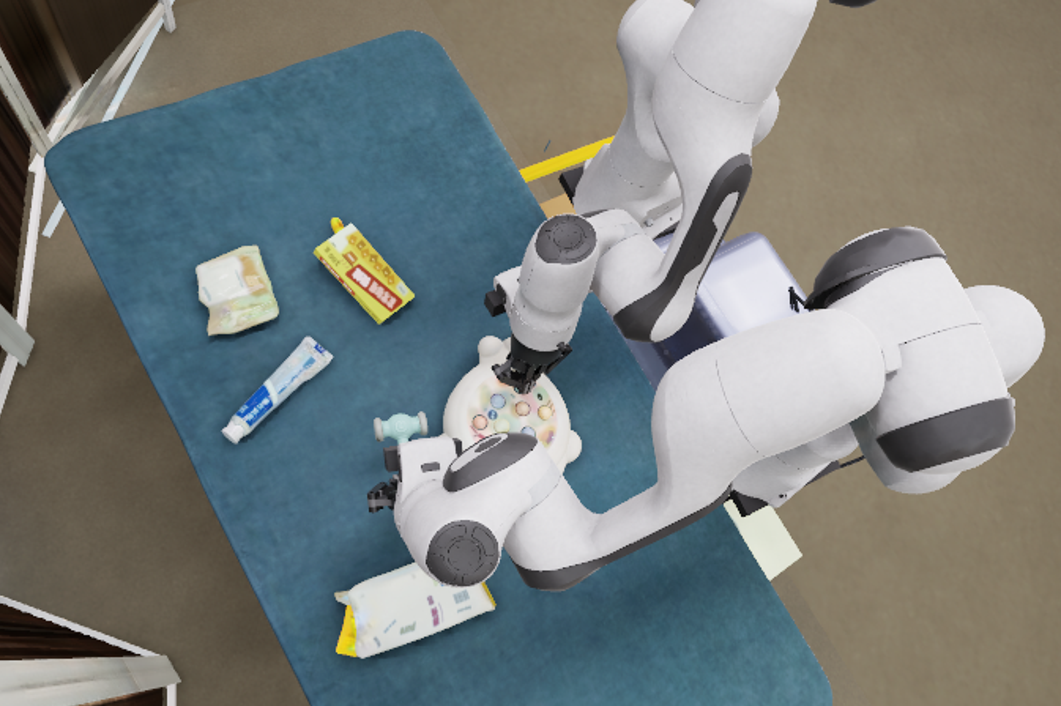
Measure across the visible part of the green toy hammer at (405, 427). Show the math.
Physical span ≈ 7.2 cm
Endpoints: (375, 432), (427, 425)
Apparent span = sqrt((427 - 375)^2 + (432 - 425)^2) = 52 px
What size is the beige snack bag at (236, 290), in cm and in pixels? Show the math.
Physical span ≈ 10.6 cm
Endpoints: (202, 302), (269, 279)
Apparent span = sqrt((269 - 202)^2 + (302 - 279)^2) = 71 px
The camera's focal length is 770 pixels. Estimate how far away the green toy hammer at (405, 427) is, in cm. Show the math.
Distance from the camera = focal length * physical span / apparent span = 770 * 7.2 / 52 = 106.6 cm
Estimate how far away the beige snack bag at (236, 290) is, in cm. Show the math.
Distance from the camera = focal length * physical span / apparent span = 770 * 10.6 / 71 = 115.0 cm
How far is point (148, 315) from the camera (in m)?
1.163
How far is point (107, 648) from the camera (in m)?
1.472
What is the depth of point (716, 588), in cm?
121.2
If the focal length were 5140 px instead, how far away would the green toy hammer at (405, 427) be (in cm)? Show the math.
Distance from the camera = focal length * physical span / apparent span = 5140 * 7.2 / 52 = 711.7 cm
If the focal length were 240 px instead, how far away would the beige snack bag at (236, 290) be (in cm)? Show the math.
Distance from the camera = focal length * physical span / apparent span = 240 * 10.6 / 71 = 35.8 cm
